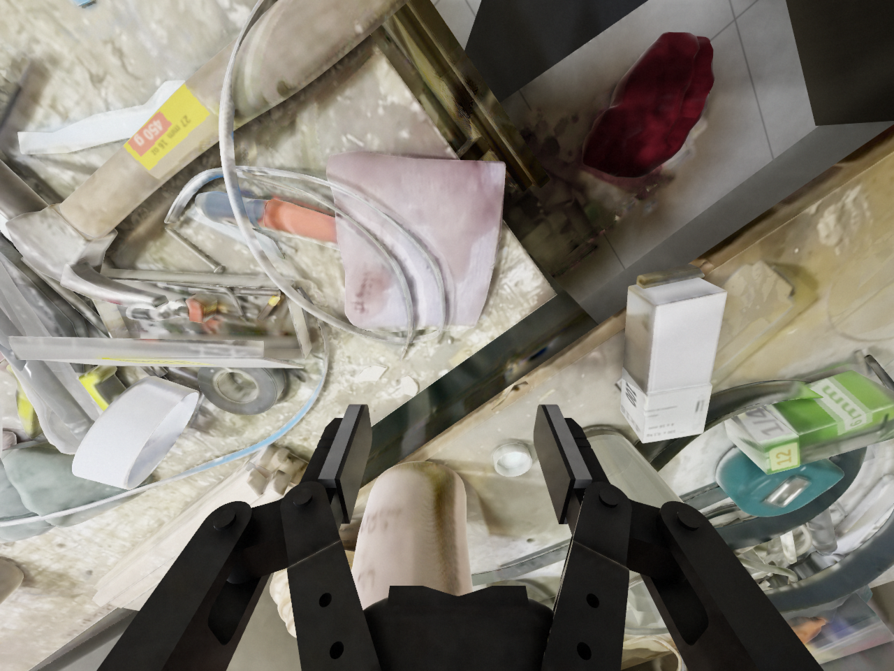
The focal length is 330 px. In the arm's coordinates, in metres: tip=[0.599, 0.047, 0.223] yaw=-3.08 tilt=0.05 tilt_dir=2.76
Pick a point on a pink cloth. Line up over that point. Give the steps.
Pink cloth: pixel (464, 222)
Spot straight below the gripper: (443, 301)
Error right in the image ≈ 0.015 m
Error up in the image ≈ 0.055 m
Image right, in the arm's axes = (cos(yaw), sin(yaw)) = (cos(-3.08), sin(-3.08)) = (-0.998, -0.062)
Image up, in the arm's axes = (-sin(yaw), cos(yaw)) = (0.062, -0.998)
Move = error right × image right + error up × image up = 0.015 × (-0.998, -0.062) + 0.055 × (0.062, -0.998) = (-0.012, -0.056) m
New position = tip + move = (0.599, 0.047) + (-0.012, -0.056) = (0.587, -0.009) m
Distance to move = √((-0.012)² + (-0.056)²) = 0.057 m
Lined up before the move (within 0.02 m)? 0.057 ≥ 0.02, so no
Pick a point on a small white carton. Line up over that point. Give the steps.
Small white carton: pixel (668, 404)
Spot straight below the gripper: (443, 301)
Error right in the image ≈ 0.135 m
Error up in the image ≈ -0.037 m
Image right, in the arm's axes = (cos(yaw), sin(yaw)) = (cos(-3.08), sin(-3.08)) = (-0.998, -0.062)
Image up, in the arm's axes = (-sin(yaw), cos(yaw)) = (0.062, -0.998)
Move = error right × image right + error up × image up = 0.135 × (-0.998, -0.062) + (-0.037) × (0.062, -0.998) = (-0.137, 0.029) m
New position = tip + move = (0.599, 0.047) + (-0.137, 0.029) = (0.462, 0.076) m
Distance to move = √((-0.137)² + 0.029²) = 0.140 m
Lined up before the move (within 0.02 m)? 0.140 ≥ 0.02, so no
